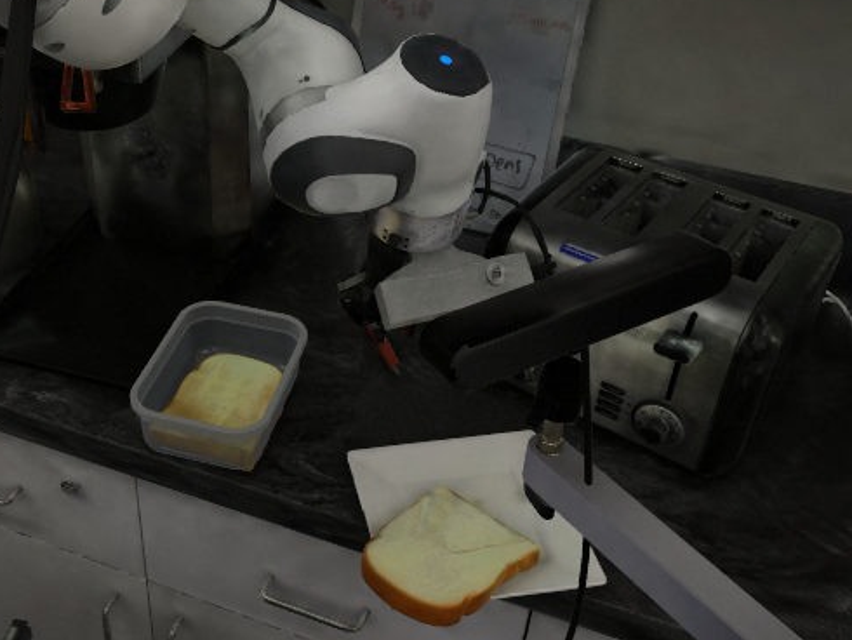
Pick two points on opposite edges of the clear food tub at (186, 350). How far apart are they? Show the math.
Physical size ≈ 13.4 cm
Opposite edges: (154, 352), (281, 409)
Size in pixels = √((281 - 154)² + (409 - 352)²) = 139 px
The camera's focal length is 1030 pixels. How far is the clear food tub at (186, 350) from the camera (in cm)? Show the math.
Distance from the camera = focal length · physical size / size in pixels = 1030 · 13.4 / 139 = 99.3 cm
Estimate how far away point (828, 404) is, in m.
1.063
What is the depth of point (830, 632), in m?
0.838
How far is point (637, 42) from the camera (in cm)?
121.0
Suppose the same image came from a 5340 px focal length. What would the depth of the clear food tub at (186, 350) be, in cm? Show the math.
Distance from the camera = focal length · physical size / size in pixels = 5340 · 13.4 / 139 = 514.8 cm
